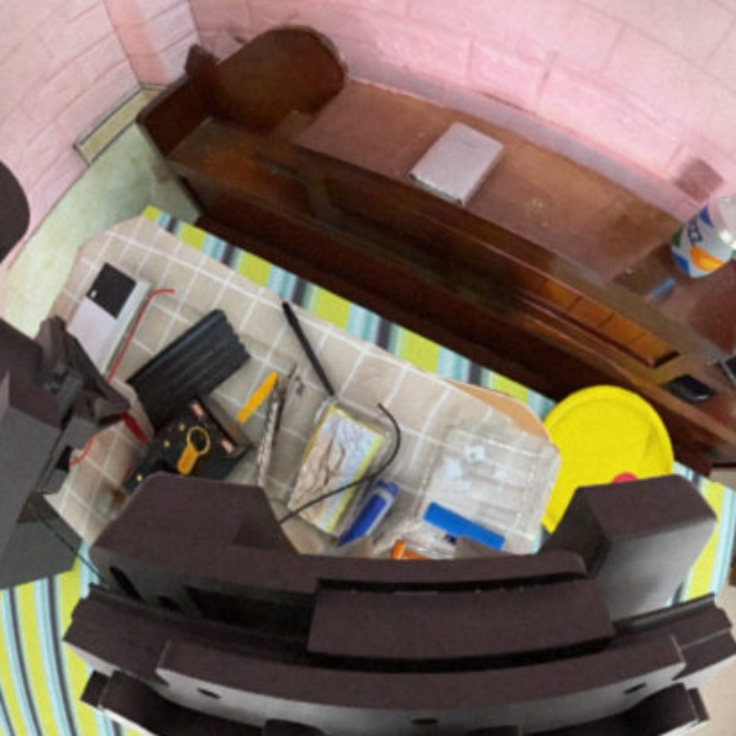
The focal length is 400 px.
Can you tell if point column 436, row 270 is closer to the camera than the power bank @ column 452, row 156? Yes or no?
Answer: no
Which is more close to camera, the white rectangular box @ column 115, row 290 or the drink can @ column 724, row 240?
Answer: the drink can
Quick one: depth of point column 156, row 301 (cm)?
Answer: 38.4 cm
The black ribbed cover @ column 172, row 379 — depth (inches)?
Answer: 14.3 in
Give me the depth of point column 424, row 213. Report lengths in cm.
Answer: 42.1 cm
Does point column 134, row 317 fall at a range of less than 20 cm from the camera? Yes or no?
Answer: no
